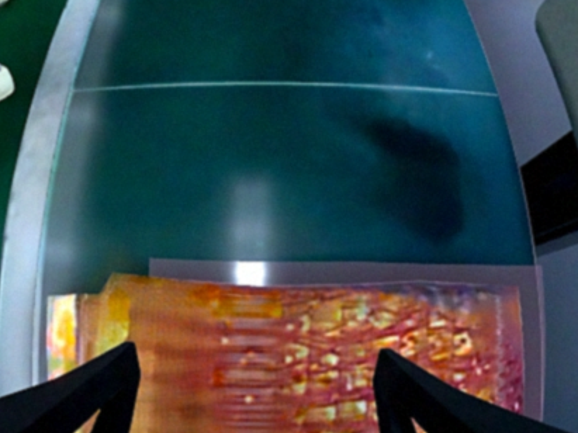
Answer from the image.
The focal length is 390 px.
distance camera to the grey metal rail at (45, 132): 27 centimeters
viewer distance to point (491, 367): 24 centimeters
depth at point (364, 215): 28 centimeters
